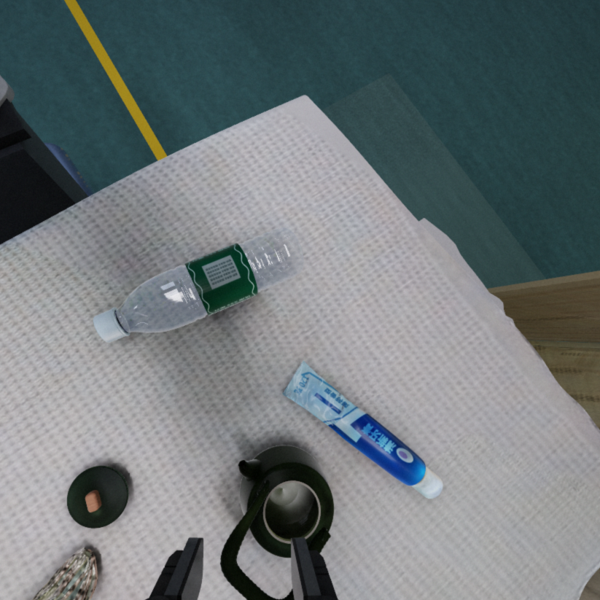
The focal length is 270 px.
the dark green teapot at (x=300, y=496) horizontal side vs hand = Right.
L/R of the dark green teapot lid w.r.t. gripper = Left.
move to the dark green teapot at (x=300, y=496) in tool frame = 52 millimetres right, 56 millimetres down, 191 millimetres forward.
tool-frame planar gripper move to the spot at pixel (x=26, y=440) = 249 millimetres left, 12 millimetres up.
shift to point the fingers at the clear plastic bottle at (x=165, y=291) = 88 millimetres left, 167 millimetres up.
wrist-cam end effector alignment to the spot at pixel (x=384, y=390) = 163 millimetres right, 63 millimetres up.
